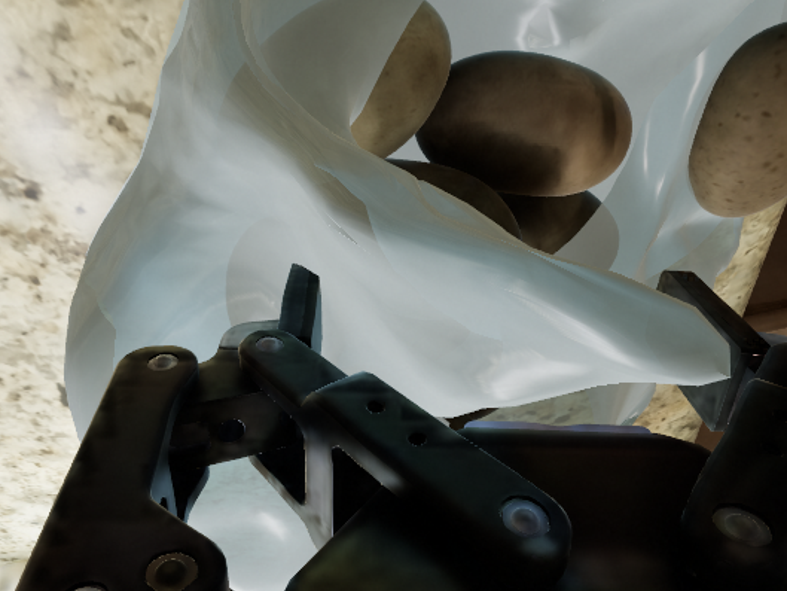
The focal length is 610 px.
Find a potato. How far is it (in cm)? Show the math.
Location: (746, 145)
Edge pixels: (757, 32), (757, 212)
Apparent size = 212 - 32 = 180 px
Real size: about 6.3 cm
Distance = focal length * real size / apparent size = 610 * 6.3 / 180 = 21.4 cm
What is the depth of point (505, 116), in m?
0.180
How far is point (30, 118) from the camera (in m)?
0.207
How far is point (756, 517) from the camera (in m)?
0.073
